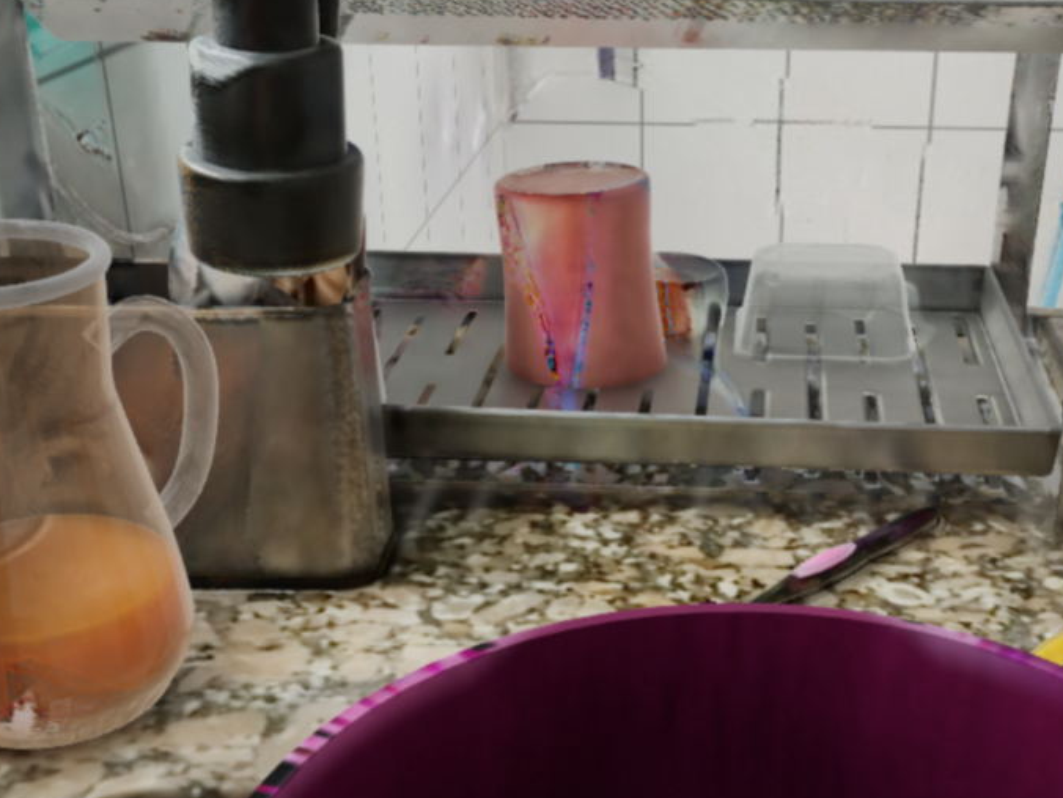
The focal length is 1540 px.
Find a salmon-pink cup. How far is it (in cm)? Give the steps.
Position in the image: (610, 302)
Edge pixels: (572, 162), (587, 388)
Apparent span = √((587 - 572)² + (388 - 162)²) = 226 px
Real span ≈ 12.8 cm
Depth = focal length × real span / apparent span = 1540 × 12.8 / 226 = 87.2 cm
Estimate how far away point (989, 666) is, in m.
0.161
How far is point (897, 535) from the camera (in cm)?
71.2
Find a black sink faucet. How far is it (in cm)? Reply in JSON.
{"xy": [293, 211], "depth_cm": 40.8}
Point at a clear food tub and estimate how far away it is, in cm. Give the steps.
Position in the image: (842, 293)
Edge pixels: (743, 301), (907, 305)
Apparent span = √((907 - 743)² + (305 - 301)²) = 164 px
Real span ≈ 9.1 cm
Depth = focal length × real span / apparent span = 1540 × 9.1 / 164 = 85.5 cm
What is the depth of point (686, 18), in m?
0.645
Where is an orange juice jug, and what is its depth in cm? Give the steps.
Position in the image: (55, 529)
Edge pixels: (22, 219), (82, 741)
Apparent span = √((82 - 22)² + (741 - 219)²) = 525 px
Real span ≈ 18.8 cm
Depth = focal length × real span / apparent span = 1540 × 18.8 / 525 = 55.1 cm
